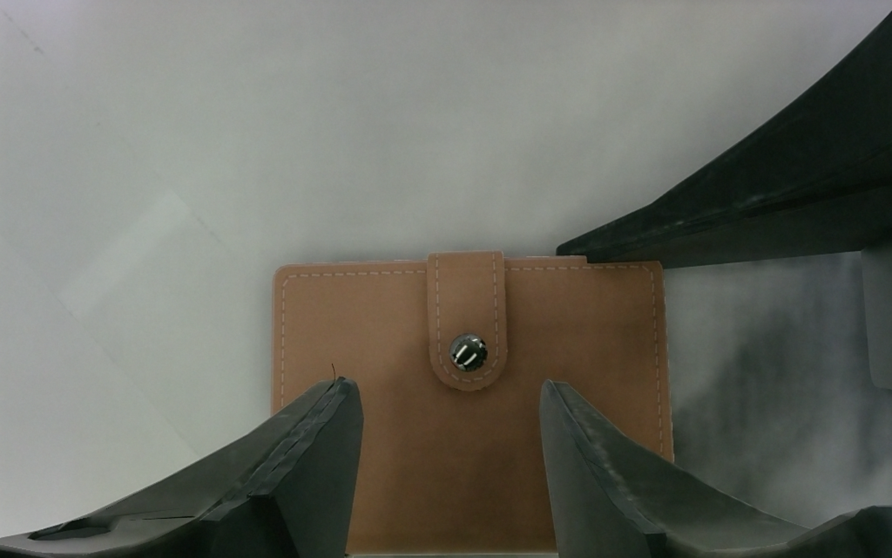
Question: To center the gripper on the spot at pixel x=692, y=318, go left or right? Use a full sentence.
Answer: In the photo, the spot at pixel x=692, y=318 is found to the right of the gripper.

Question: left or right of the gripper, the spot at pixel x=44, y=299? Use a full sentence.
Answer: The spot at pixel x=44, y=299 lies to the gripper's left.

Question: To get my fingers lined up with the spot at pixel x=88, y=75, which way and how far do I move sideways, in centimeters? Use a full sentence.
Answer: To be in line with the spot at pixel x=88, y=75, the fingertips should slide 11.7 centimeters to the left.

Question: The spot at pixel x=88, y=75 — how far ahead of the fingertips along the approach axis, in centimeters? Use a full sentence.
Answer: The remaining forward travel before the fingers are even with the spot at pixel x=88, y=75 is 11.5 centimeters.

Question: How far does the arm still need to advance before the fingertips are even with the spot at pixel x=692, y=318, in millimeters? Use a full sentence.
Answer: Depth-wise, along the approach, the spot at pixel x=692, y=318 lies in front of the fingers by 49 millimeters.

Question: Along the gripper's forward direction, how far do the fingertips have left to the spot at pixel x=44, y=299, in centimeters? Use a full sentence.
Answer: For the fingertips to be even with the spot at pixel x=44, y=299, the arm must advance 5.7 centimeters.

